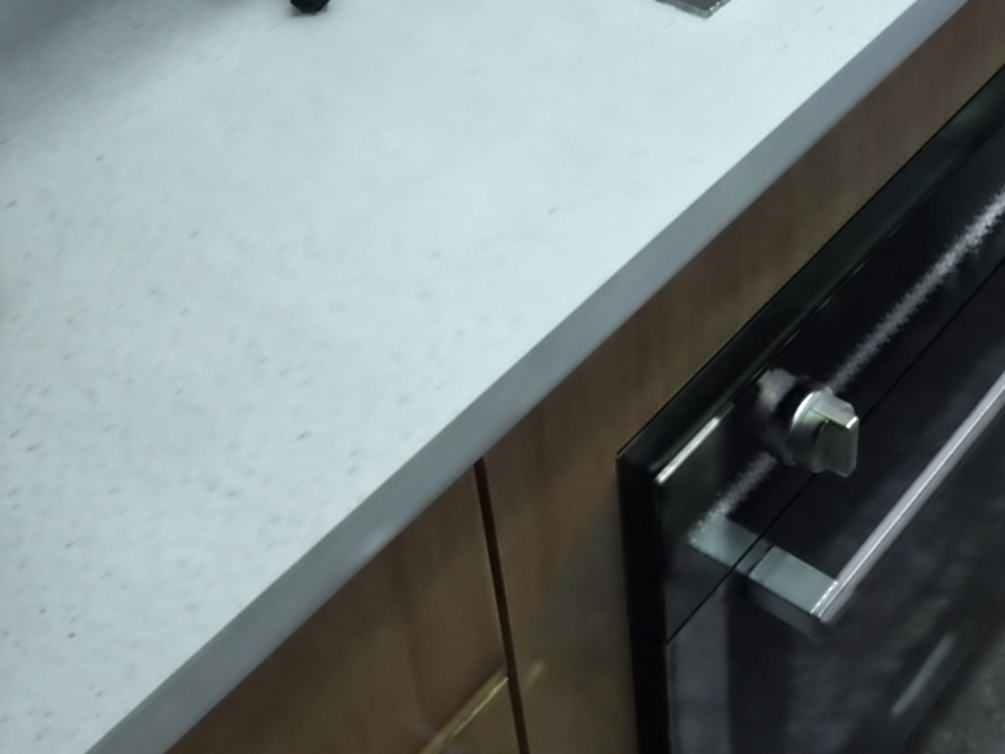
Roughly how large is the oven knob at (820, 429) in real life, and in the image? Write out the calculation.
Physical span: about 4.3 cm
Edge pixels: (809, 470), (831, 390)
Apparent span = sqrt((831 - 809)^2 + (470 - 390)^2) = 83 px
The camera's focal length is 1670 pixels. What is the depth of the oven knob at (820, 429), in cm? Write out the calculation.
Distance from the camera = focal length * physical span / apparent span = 1670 * 4.3 / 83 = 86.5 cm
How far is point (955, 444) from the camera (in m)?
0.94
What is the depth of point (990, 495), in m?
1.22
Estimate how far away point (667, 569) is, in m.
0.78
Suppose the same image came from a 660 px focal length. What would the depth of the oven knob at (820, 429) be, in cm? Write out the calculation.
Distance from the camera = focal length * physical span / apparent span = 660 * 4.3 / 83 = 34.2 cm
